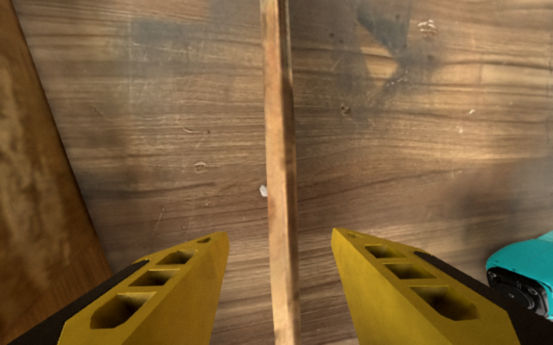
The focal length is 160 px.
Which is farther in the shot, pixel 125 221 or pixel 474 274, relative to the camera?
pixel 474 274

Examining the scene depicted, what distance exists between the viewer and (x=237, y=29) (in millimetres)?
218

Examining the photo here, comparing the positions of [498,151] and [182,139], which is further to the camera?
[498,151]

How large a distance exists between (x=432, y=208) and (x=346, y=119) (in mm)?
210

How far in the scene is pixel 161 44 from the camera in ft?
0.674

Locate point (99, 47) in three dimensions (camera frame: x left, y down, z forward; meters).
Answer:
(0.214, -0.151, 0.196)

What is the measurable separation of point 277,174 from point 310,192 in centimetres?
12.6

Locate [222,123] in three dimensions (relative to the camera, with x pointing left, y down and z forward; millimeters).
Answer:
(73, -66, 218)

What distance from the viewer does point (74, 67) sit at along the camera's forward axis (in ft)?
0.632

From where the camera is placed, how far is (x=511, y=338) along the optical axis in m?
0.031

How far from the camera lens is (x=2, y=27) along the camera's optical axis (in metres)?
0.166

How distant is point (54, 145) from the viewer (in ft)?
0.598

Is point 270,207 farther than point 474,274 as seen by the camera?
No

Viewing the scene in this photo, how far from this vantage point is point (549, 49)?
0.978 ft

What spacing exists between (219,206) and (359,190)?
209 mm

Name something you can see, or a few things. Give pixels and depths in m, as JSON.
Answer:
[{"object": "long narrow wooden plank", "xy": [289, 326], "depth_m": 0.131}]

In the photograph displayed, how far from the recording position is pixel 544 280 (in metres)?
0.222

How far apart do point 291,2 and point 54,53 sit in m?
0.301
